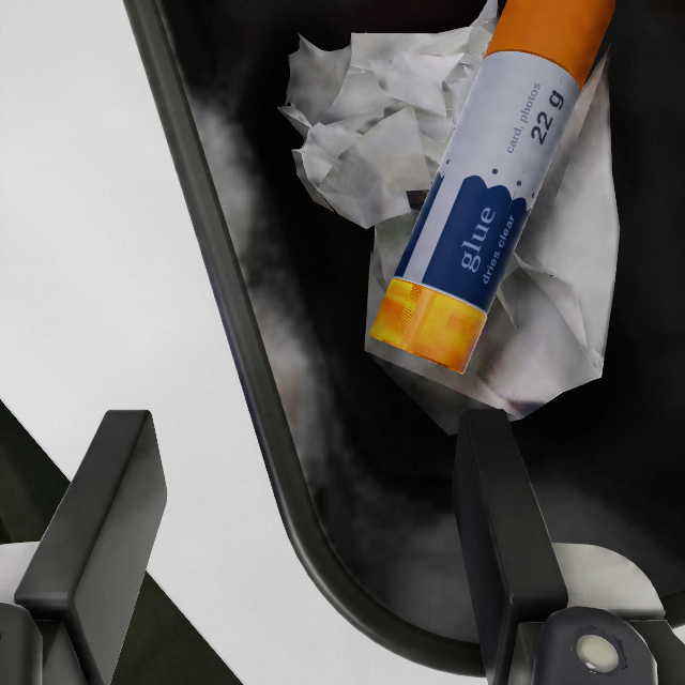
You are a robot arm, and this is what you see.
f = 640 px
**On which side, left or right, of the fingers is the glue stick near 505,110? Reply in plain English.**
The side of the gripper that the glue stick near 505,110 is on is the right.

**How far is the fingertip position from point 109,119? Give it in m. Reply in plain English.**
Point 109,119 lies roughly 0.229 m from the fingertips.

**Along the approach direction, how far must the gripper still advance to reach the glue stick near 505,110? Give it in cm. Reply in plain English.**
The fingertips would draw level with the glue stick near 505,110 after a forward move of 7.4 cm.

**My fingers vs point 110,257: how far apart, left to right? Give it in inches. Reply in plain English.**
The side-to-side move that centers the gripper on point 110,257 is 3.7 in to the left.

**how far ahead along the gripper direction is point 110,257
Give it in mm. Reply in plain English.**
Along the gripper's pointing direction, point 110,257 lies ahead of the fingertips by 169 mm.

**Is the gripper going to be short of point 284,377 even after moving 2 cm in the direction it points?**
no

